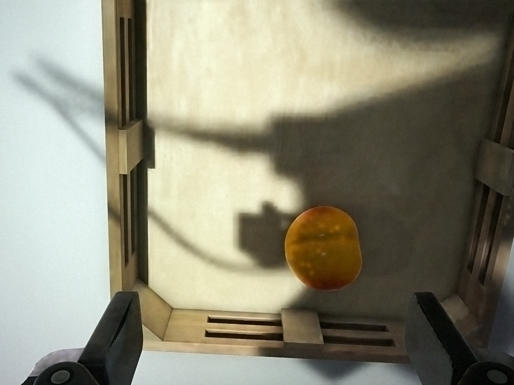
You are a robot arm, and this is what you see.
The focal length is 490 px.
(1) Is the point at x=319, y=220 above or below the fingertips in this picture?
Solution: above
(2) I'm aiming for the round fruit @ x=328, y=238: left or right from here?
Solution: right
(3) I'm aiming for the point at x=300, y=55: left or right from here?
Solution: right
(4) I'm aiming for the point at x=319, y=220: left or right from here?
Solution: right
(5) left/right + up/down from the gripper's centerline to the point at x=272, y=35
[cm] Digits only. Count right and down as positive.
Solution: [0.6, -8.2]
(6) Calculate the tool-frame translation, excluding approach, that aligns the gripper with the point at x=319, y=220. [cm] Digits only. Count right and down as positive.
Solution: [3.8, 4.0]
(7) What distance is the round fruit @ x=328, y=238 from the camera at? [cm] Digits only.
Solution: 33.4
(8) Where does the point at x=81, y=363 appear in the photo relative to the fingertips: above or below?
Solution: below
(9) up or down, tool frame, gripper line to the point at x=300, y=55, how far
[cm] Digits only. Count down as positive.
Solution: -6.8
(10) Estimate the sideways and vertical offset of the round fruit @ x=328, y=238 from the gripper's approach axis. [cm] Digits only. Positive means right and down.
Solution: [4.3, 4.9]
